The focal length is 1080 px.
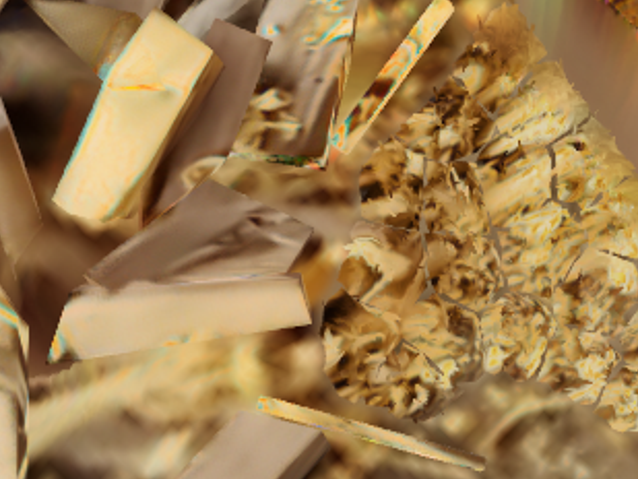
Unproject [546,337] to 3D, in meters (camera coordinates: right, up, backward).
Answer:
(0.156, -0.067, -0.734)

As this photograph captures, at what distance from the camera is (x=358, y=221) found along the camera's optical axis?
0.724 m

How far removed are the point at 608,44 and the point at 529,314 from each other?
189 millimetres

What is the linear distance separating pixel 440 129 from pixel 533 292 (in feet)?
0.432

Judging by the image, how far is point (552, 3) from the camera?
721mm

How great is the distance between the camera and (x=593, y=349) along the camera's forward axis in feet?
2.377

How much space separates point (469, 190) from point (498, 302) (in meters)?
0.080

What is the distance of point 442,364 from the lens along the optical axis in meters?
0.728

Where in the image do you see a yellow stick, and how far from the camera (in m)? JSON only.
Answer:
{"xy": [432, 25], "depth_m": 0.741}

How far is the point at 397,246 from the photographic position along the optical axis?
72.1cm

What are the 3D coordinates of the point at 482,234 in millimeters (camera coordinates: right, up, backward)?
(114, 4, -749)

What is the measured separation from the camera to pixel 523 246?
2.465 feet

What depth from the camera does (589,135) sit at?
72.7 centimetres

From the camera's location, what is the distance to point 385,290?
0.714 metres

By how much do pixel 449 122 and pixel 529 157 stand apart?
6.1 cm
